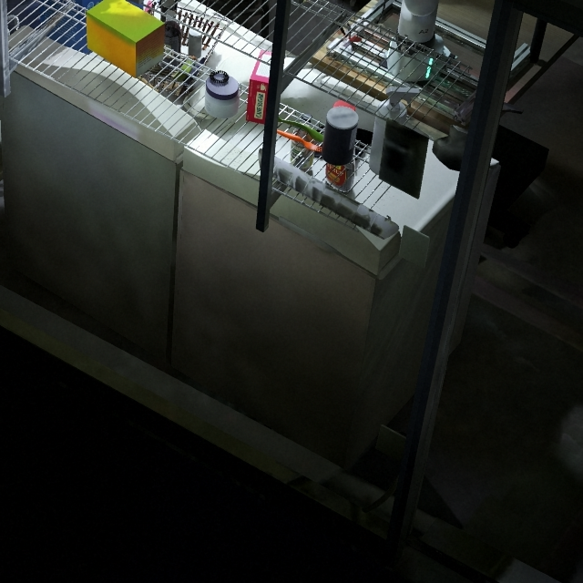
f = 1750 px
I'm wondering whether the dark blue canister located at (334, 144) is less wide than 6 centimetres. no
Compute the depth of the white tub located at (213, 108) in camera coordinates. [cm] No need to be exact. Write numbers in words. four hundred sixty-four centimetres
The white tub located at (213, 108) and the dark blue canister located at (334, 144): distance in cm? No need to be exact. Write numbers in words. thirty-six centimetres
